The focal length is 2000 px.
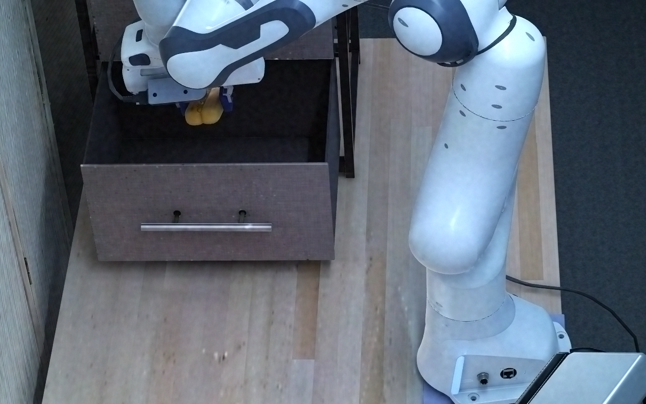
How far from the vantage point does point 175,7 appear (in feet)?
8.854

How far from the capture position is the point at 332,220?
297.8 centimetres

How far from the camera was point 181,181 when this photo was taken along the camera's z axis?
9.618ft

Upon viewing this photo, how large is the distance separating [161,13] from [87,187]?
36.4cm

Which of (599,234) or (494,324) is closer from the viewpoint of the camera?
(494,324)

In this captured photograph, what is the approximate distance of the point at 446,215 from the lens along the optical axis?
2560mm

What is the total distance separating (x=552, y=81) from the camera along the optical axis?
14.955ft

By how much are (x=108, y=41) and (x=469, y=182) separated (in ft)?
2.447

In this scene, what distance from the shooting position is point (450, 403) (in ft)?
9.351

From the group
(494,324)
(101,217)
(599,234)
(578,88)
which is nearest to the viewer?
(494,324)

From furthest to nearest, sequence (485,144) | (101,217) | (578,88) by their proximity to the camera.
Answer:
1. (578,88)
2. (101,217)
3. (485,144)

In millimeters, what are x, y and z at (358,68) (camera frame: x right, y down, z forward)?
(60, -226, 3383)

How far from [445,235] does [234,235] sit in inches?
20.96

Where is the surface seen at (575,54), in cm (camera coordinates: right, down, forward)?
(58.5, -34.2, 462.2)

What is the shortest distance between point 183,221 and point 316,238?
0.202 metres

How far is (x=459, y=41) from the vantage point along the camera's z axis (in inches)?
93.90

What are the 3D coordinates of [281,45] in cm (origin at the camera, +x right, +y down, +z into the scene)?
(-5.3, -20.1, 256.2)

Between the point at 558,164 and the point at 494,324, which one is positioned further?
the point at 558,164

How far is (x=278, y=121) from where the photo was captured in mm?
3213

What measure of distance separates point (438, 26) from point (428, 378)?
2.217ft

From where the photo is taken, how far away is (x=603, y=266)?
4.129 m

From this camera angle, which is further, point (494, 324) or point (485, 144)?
point (494, 324)

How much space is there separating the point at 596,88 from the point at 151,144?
1.583 meters
